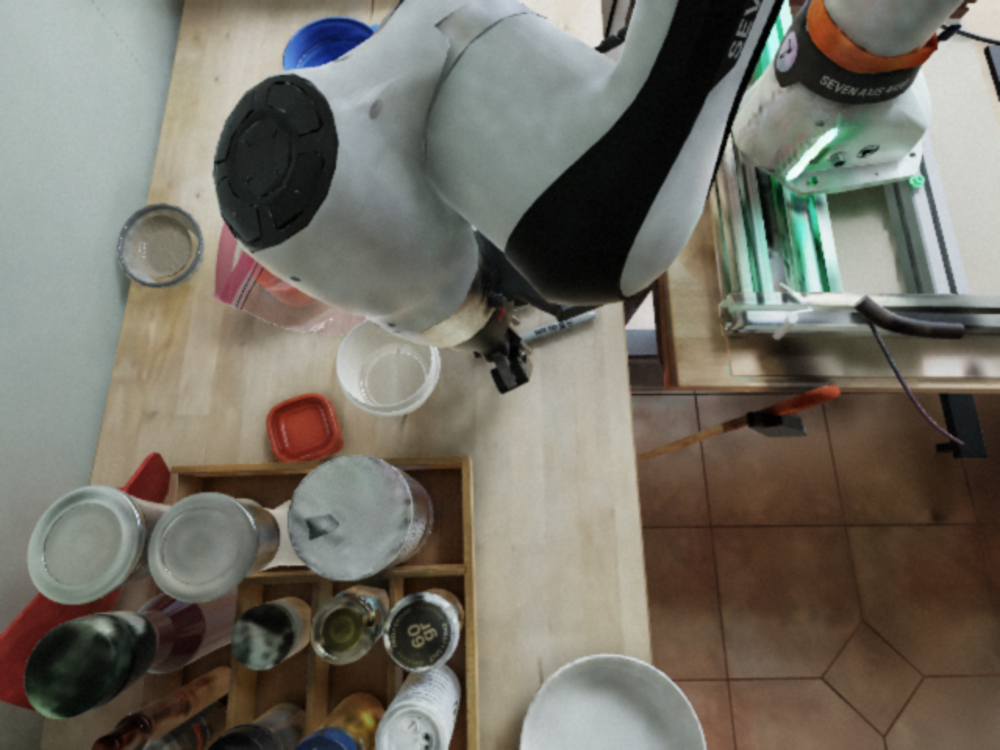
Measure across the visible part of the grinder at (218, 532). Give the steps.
Actual size ~ 5.8 cm
Edges: (210, 492), (231, 588)
Size in pixels = sqrt((231 - 210)**2 + (588 - 492)**2) = 98 px
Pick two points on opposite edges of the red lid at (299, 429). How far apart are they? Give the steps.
Actual size ~ 6.8 cm
Edges: (269, 437), (338, 420)
Size in pixels = sqrt((338 - 269)**2 + (437 - 420)**2) = 71 px
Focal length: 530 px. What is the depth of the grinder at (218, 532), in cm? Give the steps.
Depth = focal length * actual size / size in pixels = 530 * 5.8 / 98 = 31.4 cm
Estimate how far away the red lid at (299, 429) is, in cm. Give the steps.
Depth = focal length * actual size / size in pixels = 530 * 6.8 / 71 = 50.8 cm
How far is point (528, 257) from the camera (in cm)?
22.7
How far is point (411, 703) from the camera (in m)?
0.36
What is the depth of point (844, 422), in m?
1.46
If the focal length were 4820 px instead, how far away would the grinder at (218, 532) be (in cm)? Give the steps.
Depth = focal length * actual size / size in pixels = 4820 * 5.8 / 98 = 285.3 cm
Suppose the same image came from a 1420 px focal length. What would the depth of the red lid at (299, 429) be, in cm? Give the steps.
Depth = focal length * actual size / size in pixels = 1420 * 6.8 / 71 = 136.0 cm
